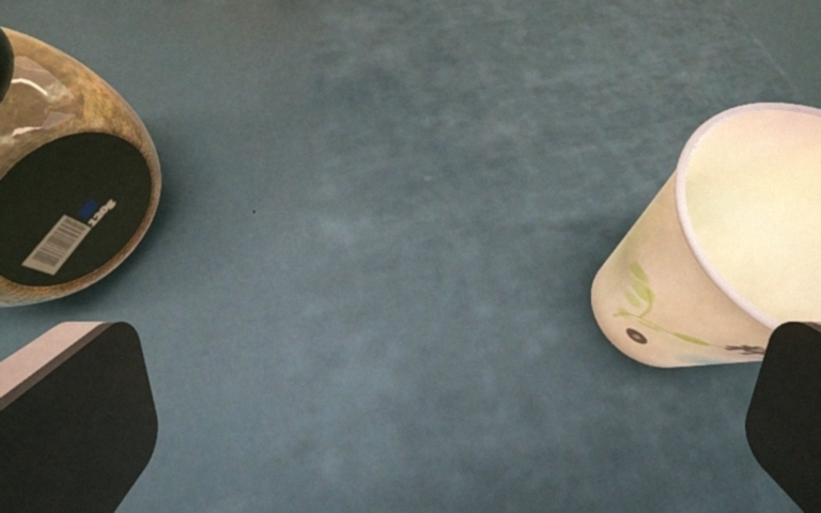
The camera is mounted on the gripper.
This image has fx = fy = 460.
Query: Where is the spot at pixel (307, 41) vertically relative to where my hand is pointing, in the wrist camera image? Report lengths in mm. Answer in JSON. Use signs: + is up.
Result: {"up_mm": 64}
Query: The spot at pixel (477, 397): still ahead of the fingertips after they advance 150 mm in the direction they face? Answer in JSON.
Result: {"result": false}
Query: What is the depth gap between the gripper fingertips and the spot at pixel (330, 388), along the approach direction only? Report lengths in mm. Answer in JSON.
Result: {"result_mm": 91}
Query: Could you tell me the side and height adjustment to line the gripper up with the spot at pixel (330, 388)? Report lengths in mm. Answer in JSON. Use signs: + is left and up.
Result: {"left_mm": 37, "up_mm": -71}
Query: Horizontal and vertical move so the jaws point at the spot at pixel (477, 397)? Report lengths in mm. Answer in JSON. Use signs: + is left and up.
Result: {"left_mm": -20, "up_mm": -74}
